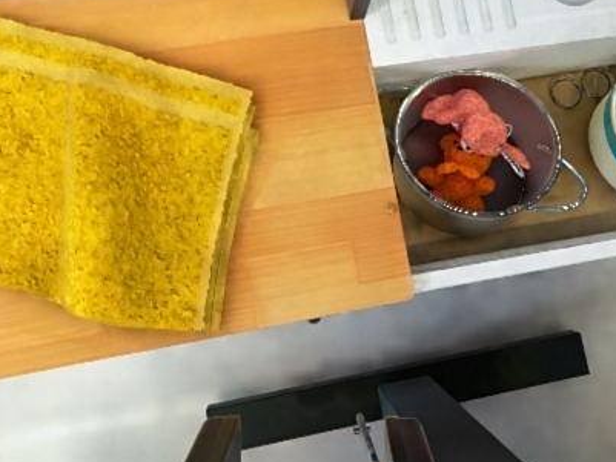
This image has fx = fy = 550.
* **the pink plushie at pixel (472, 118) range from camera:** 41 cm
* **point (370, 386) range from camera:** 90 cm
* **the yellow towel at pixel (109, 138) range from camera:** 33 cm
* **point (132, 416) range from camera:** 93 cm
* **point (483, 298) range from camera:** 96 cm
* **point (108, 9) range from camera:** 37 cm
